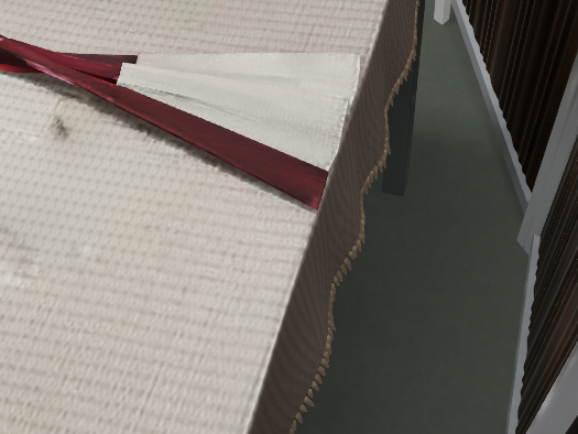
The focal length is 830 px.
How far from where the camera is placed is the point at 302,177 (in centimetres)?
62.0

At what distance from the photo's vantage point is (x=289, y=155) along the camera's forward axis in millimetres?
628

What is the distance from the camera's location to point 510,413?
1188 millimetres

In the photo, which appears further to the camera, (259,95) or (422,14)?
(422,14)

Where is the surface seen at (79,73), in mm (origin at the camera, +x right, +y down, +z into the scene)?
(-169, -116, 676)

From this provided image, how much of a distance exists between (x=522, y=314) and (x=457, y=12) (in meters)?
0.625

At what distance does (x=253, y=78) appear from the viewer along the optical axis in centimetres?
67.7

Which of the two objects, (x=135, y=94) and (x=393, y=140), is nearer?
(x=135, y=94)

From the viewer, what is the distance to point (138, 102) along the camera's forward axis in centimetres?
65.9

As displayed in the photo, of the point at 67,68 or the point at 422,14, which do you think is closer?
the point at 67,68

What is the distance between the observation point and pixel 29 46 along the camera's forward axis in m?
0.696

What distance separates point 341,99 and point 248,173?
3.57 inches

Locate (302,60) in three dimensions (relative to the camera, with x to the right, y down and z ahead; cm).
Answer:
(1.1, -12.9, 68.3)

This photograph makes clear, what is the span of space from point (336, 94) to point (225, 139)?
9.7cm

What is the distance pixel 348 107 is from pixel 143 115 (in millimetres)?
161

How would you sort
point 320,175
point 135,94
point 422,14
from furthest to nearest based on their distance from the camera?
point 422,14
point 135,94
point 320,175

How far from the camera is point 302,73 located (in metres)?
0.677

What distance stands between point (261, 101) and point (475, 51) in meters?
0.990

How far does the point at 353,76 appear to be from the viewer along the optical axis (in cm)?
67.1

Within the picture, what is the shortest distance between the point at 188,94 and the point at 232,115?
3.9cm

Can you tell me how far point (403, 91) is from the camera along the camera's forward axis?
1.270 metres

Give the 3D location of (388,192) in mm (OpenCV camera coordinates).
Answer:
(180, -45, 1503)

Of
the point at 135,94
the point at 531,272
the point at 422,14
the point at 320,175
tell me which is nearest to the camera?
the point at 320,175
